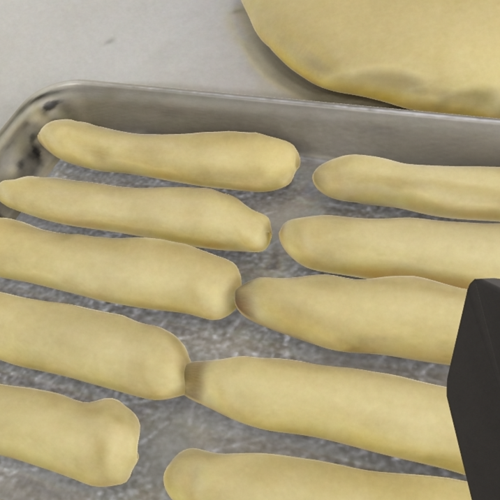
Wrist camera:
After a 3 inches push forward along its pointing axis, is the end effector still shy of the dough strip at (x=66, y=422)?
Yes.

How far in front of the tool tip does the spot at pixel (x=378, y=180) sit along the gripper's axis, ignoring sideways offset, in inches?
11.1 inches.

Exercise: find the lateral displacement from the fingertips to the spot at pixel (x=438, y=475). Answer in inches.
Right: 4.3 inches.

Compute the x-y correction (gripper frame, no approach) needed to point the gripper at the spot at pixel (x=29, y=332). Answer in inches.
Left: 1.7 inches, then down: 5.9 inches.

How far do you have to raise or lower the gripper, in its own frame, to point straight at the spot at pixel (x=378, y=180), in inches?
Down: 4.5 inches.

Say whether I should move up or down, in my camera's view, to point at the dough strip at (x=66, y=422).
Down.

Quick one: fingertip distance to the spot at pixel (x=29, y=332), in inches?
10.5 inches.

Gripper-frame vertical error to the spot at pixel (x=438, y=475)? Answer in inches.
Down: 6.8 inches.

